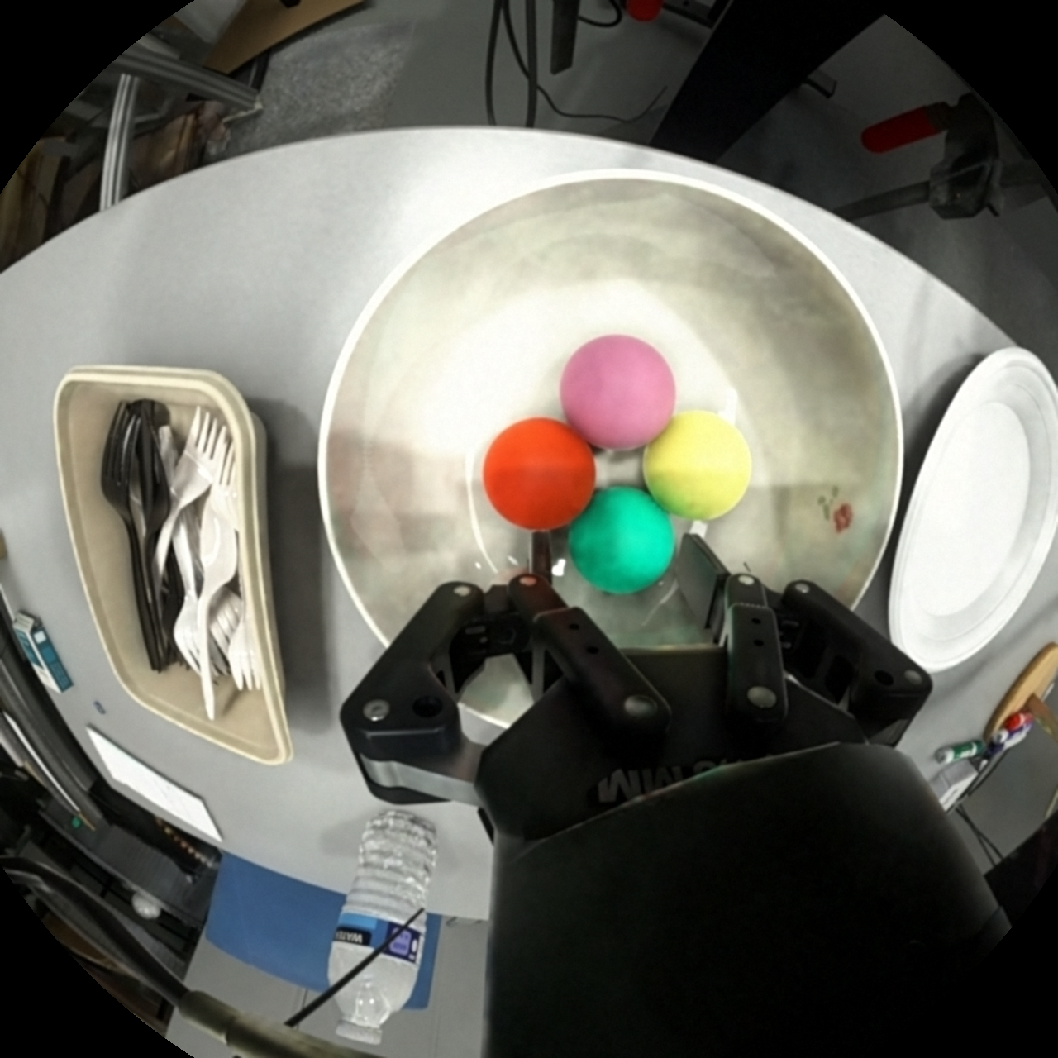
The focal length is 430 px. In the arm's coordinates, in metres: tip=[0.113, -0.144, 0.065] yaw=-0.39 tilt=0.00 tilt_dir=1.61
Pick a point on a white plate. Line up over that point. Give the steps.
White plate: pixel (974, 574)
Going straight down, the gripper lands at: (610, 540)
Error right in the picture ~ 0.291 m
Error up in the picture ~ -0.030 m
Picture right, in the arm's axes = (cos(yaw), sin(yaw)) = (cos(-0.39), sin(-0.39)) = (0.925, -0.380)
Picture up, in the arm's axes = (-sin(yaw), cos(yaw)) = (0.380, 0.925)
Move = error right * picture right + error up * picture up = 0.291 * (0.925, -0.380) + (-0.030) * (0.380, 0.925) = (0.258, -0.138) m
Goal = tip + move = (0.113, -0.144) + (0.258, -0.138) = (0.371, -0.282) m
Length of the move = sqrt(0.258**2 + (-0.138)**2) = 0.293 m
Already lined up (within 0.02 m)? 0.293 >= 0.02, so no
